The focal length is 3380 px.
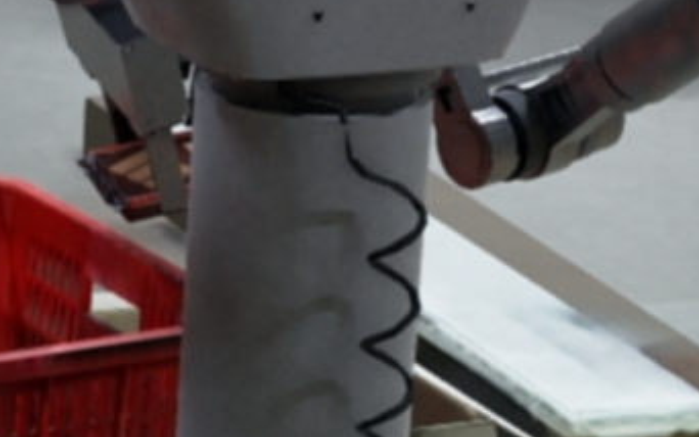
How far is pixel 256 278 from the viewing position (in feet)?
7.231

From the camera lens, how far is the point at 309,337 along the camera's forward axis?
221.0cm

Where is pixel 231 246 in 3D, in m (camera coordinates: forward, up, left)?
(2.208, -0.018, 0.077)

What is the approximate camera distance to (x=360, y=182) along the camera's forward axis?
2.186 metres

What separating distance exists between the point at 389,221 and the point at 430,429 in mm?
555

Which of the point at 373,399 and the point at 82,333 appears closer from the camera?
the point at 373,399

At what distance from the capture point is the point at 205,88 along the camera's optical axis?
2219 mm

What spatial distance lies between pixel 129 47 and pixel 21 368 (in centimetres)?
27.5

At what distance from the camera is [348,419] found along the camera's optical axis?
2.235 meters

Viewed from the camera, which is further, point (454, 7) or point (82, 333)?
point (82, 333)

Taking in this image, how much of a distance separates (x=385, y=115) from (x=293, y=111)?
0.060 metres

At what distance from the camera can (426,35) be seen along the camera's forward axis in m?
2.157

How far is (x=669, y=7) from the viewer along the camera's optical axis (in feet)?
8.100

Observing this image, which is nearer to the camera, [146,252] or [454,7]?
[454,7]

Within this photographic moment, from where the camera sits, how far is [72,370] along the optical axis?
2.521 metres

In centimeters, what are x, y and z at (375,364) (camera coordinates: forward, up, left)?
(223.5, -9.6, -1.7)

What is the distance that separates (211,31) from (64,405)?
0.521m
